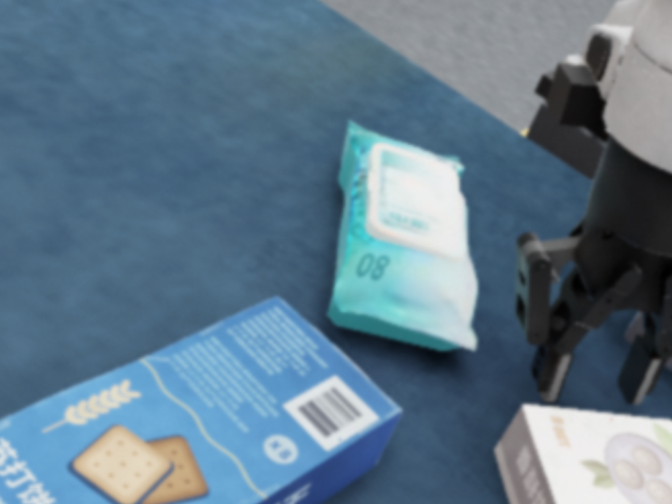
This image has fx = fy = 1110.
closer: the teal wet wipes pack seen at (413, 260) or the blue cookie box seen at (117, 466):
blue cookie box
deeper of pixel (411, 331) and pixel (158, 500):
pixel (411, 331)
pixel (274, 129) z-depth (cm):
82.1
